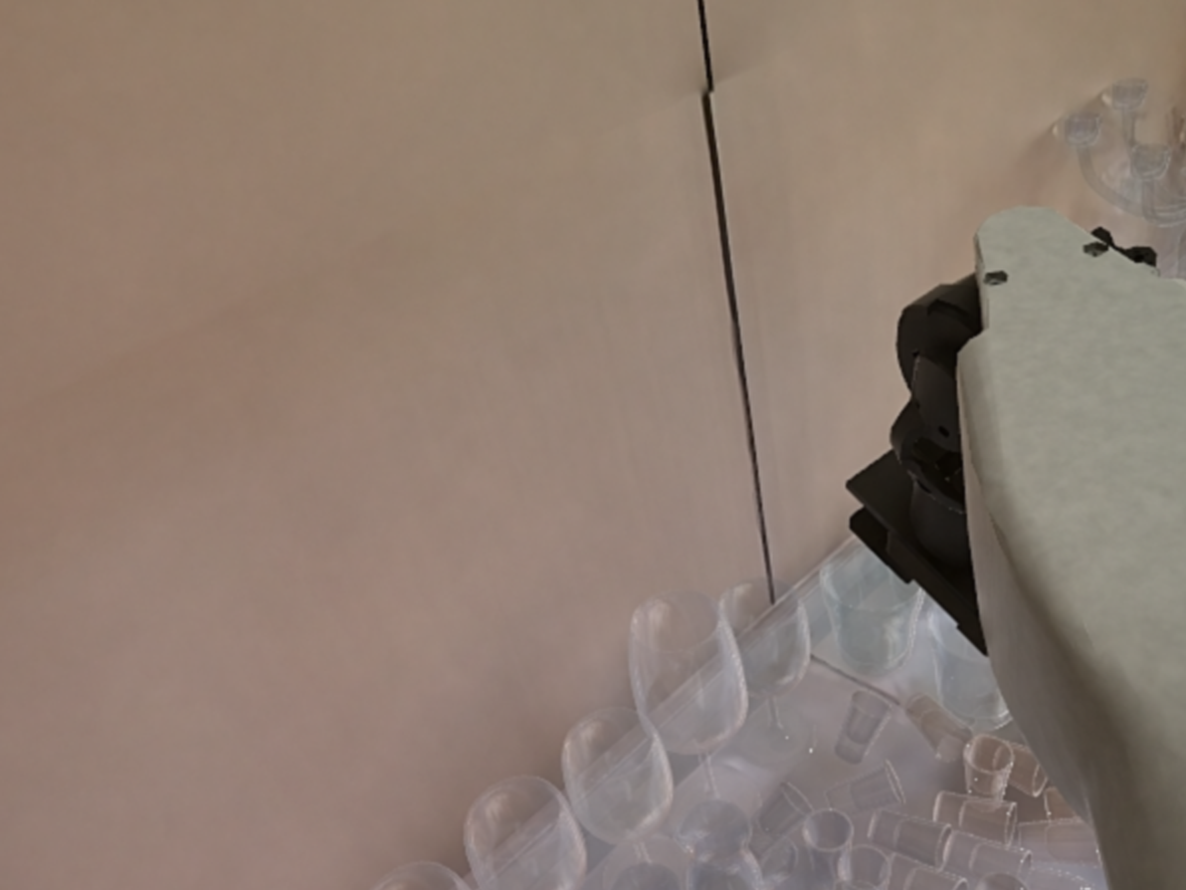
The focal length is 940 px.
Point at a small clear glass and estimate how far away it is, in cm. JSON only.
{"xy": [870, 719], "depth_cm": 72.6}
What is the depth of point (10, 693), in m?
0.40
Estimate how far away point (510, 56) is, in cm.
46.7
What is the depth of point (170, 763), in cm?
46.5
